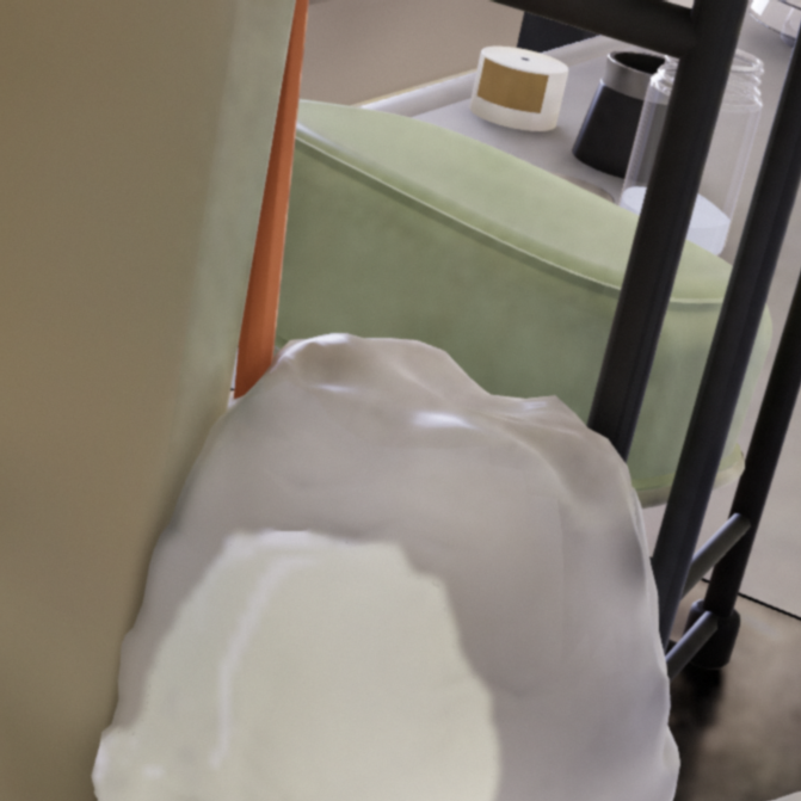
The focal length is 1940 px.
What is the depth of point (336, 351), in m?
0.332
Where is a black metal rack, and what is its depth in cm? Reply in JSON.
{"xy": [731, 548], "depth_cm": 53.0}
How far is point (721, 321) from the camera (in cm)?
40.4
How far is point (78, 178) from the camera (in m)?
0.313
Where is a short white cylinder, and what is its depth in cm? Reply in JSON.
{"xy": [525, 85], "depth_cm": 102.1}
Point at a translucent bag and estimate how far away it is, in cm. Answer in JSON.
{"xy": [523, 681], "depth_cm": 30.7}
